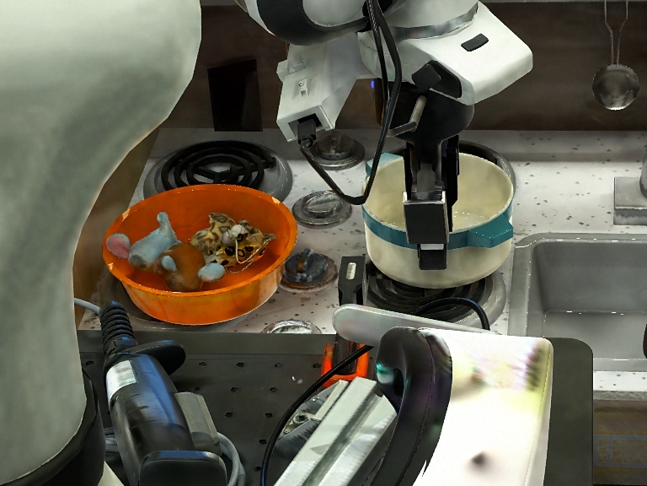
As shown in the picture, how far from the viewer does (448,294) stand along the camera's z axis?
1.461 m

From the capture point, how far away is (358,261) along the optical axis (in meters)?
1.211

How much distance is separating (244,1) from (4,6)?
54.5 cm

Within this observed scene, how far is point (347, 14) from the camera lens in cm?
120.9

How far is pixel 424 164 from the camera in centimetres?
133.5

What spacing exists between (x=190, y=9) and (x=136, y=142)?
6.2cm

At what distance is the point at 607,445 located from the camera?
1.408 metres

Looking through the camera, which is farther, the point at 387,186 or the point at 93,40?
the point at 387,186

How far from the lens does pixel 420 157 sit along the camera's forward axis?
52.40 inches

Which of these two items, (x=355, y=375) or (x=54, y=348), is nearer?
(x=54, y=348)

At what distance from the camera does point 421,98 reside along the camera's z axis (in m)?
1.294

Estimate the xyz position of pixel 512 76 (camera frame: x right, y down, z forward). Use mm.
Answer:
(132, -116, 1264)

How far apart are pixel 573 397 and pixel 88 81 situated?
0.532m

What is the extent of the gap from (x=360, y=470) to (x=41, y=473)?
0.878 ft

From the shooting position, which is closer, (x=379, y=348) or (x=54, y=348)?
(x=54, y=348)

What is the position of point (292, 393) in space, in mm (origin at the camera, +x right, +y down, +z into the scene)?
(-20, 96, 1154)

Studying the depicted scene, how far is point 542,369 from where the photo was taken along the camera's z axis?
0.922 meters
